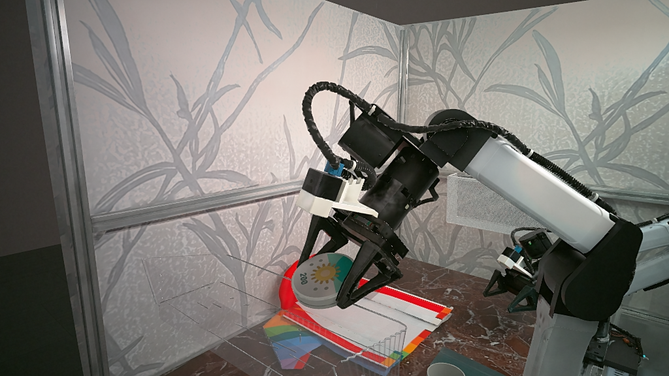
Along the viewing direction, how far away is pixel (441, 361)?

3.2ft.

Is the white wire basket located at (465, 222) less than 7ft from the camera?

Yep.

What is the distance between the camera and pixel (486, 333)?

3.6ft.

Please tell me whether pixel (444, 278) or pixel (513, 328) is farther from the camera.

Pixel (444, 278).

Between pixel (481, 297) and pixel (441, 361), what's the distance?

1.3ft.

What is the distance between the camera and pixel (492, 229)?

4.6ft.

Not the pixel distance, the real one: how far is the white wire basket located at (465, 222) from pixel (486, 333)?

1.5ft.

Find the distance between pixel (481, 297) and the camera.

4.3ft.

